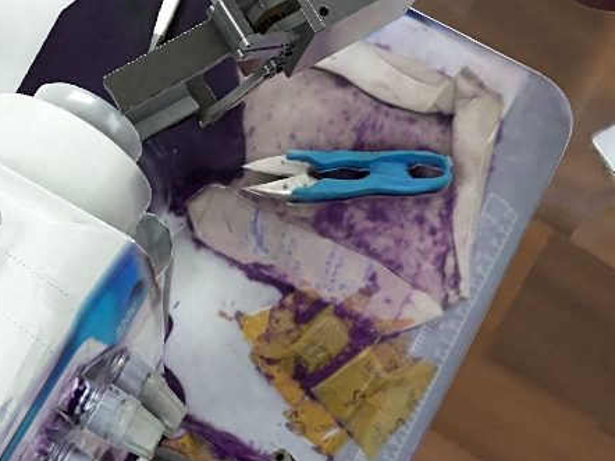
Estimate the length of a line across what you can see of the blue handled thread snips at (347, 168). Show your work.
Real size ≈ 3.0 cm
Edge pixels: (347, 150), (347, 200)
Size in pixels = 200 − 150 = 50 px
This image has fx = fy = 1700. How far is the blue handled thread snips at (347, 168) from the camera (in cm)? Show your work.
Distance = focal length × real size ÷ size in pixels = 1700 × 3.0 ÷ 50 = 102.0 cm
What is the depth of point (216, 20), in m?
0.881
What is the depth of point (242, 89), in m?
0.968
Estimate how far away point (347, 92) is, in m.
1.048
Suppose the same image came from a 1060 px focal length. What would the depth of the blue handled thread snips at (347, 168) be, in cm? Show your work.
Distance = focal length × real size ÷ size in pixels = 1060 × 3.0 ÷ 50 = 63.6 cm
